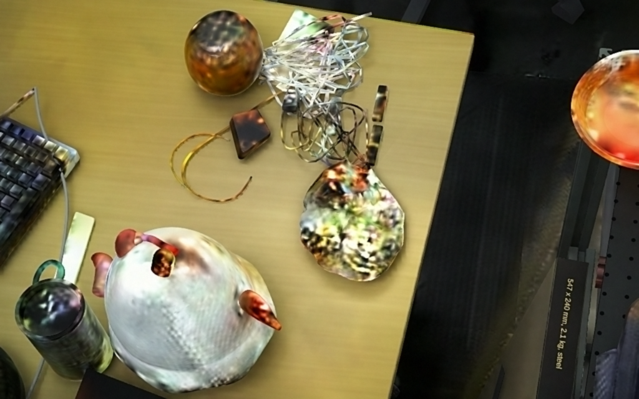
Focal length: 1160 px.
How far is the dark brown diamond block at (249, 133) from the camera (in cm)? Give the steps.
True span ≈ 5.0 cm
Edge pixels: (232, 138), (268, 129)
Span in the image = √((268 - 232)² + (138 - 129)²) = 37 px
Distance from the camera = focal length · true span / span in the image = 1160 · 5.0 / 37 = 156.8 cm
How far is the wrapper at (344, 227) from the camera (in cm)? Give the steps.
True span ≈ 13.3 cm
Edge pixels: (310, 252), (391, 194)
Span in the image = √((391 - 310)² + (252 - 194)²) = 100 px
Distance from the camera = focal length · true span / span in the image = 1160 · 13.3 / 100 = 154.3 cm
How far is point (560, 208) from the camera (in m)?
2.332
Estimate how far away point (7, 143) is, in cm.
156.5
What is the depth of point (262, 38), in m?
1.661
